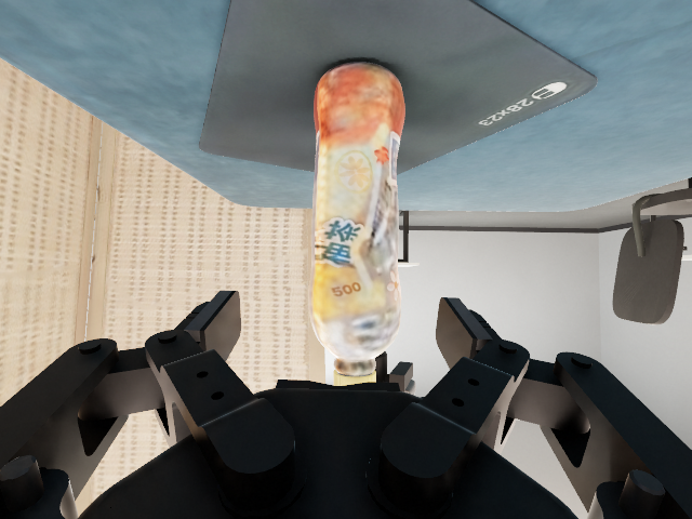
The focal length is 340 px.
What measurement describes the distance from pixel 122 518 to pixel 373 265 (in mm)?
170

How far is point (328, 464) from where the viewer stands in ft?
0.204

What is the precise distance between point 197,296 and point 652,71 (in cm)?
76.3

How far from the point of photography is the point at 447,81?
0.791 feet

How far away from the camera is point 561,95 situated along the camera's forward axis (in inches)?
10.12

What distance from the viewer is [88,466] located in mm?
82

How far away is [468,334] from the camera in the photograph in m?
0.112

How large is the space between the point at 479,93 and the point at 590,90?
0.261 ft

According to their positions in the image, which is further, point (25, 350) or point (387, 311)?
point (25, 350)

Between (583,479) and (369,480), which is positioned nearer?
(369,480)

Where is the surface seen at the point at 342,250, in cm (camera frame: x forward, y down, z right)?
(20.9, -0.6, -0.2)

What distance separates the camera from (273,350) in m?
0.734

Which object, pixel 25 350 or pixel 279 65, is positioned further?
pixel 25 350

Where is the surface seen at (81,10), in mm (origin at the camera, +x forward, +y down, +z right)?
(184, -136, -144)

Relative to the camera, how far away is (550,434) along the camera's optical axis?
0.097 meters

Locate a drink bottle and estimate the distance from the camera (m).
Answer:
[337, 285], 0.208 m

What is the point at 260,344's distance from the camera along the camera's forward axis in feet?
2.407

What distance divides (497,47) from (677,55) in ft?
0.385
